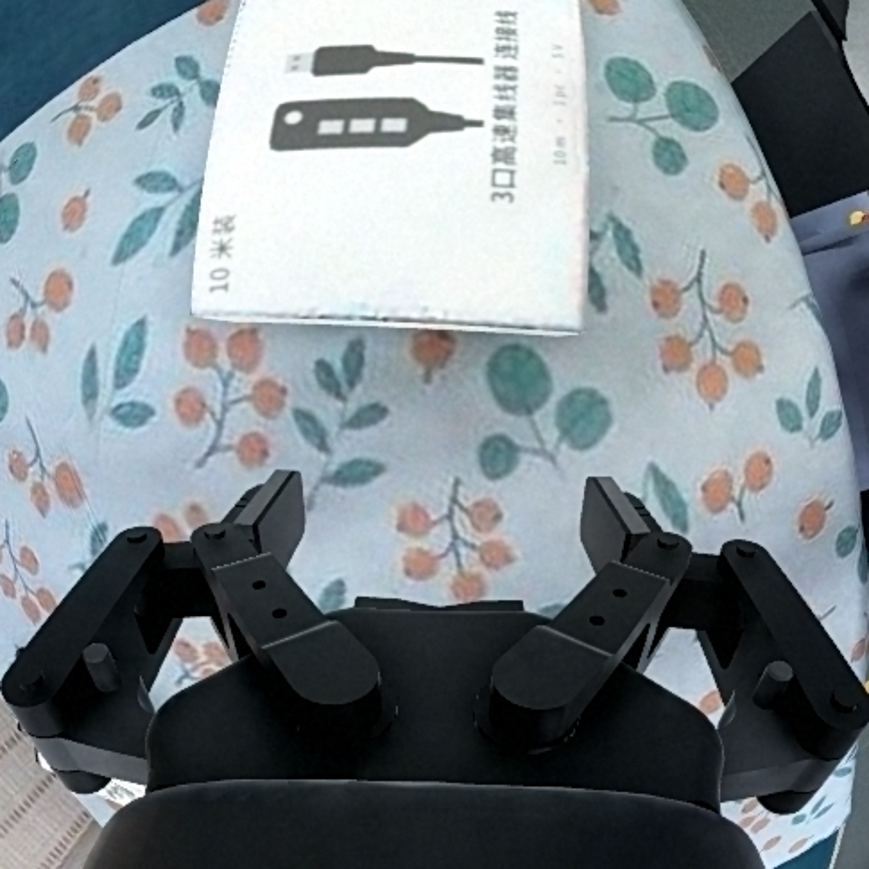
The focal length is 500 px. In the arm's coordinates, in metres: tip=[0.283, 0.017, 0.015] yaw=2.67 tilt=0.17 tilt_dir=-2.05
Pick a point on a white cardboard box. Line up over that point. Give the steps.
White cardboard box: pixel (405, 205)
Where the gripper would land: (444, 441)
Offset right in the image ~ -0.016 m
Offset up in the image ~ 0.103 m
Image right, in the arm's axes = (cos(yaw), sin(yaw)) = (cos(2.67), sin(2.67)) = (-0.891, 0.454)
Image up, in the arm's axes = (-sin(yaw), cos(yaw)) = (-0.454, -0.891)
Move = offset right * image right + offset up * image up = -0.016 * (-0.891, 0.454) + 0.103 * (-0.454, -0.891) = (-0.033, -0.099) m
New position = tip + move = (0.283, 0.017) + (-0.033, -0.099) = (0.250, -0.082) m
Length of the move = sqrt((-0.033)**2 + (-0.099)**2) = 0.104 m
Already lined up (within 0.02 m)? 0.104 >= 0.02, so no
